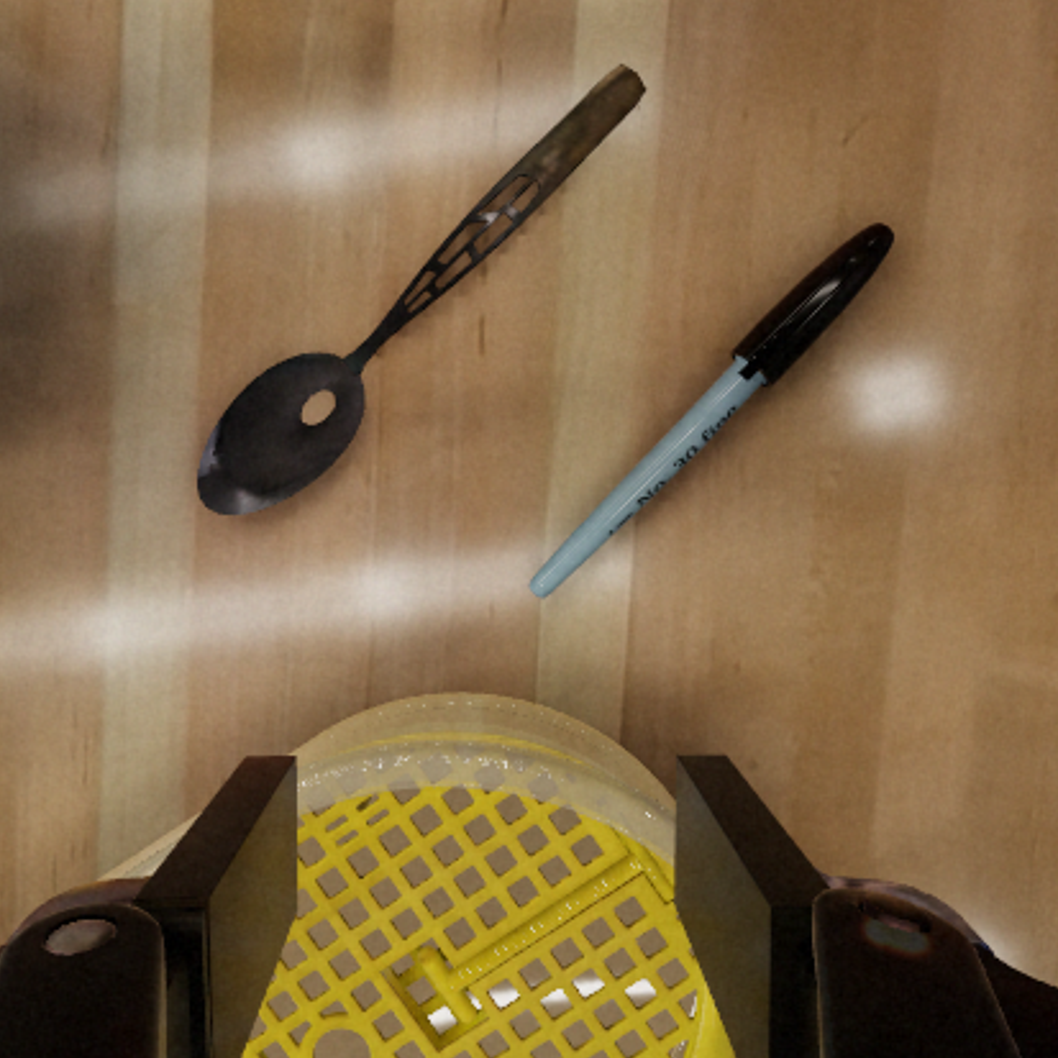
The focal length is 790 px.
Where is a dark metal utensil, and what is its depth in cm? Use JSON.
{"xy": [265, 447], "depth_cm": 23.4}
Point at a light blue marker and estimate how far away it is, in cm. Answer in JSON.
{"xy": [649, 472], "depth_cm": 22.4}
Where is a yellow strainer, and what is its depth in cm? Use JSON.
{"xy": [646, 877], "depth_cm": 22.4}
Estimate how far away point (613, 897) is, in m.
0.22
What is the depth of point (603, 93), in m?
0.23
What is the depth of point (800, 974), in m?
0.07
